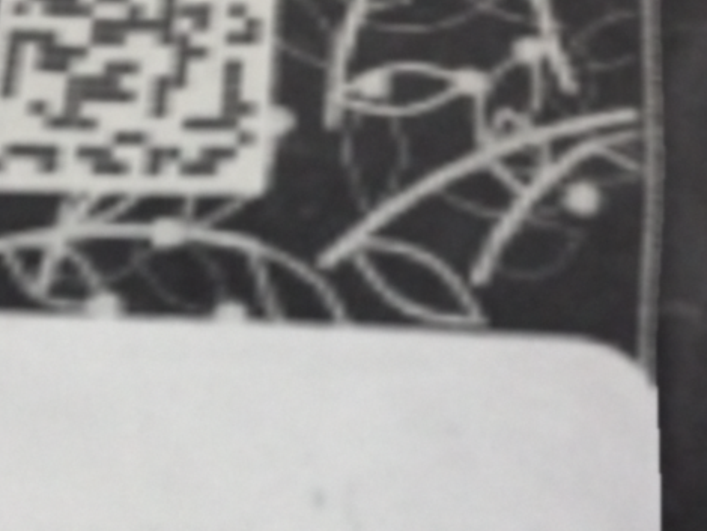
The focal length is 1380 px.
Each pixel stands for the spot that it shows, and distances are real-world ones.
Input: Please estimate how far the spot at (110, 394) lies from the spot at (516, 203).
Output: 21 mm
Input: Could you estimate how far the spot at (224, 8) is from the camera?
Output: 70 mm
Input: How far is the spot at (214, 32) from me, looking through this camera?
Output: 69 mm
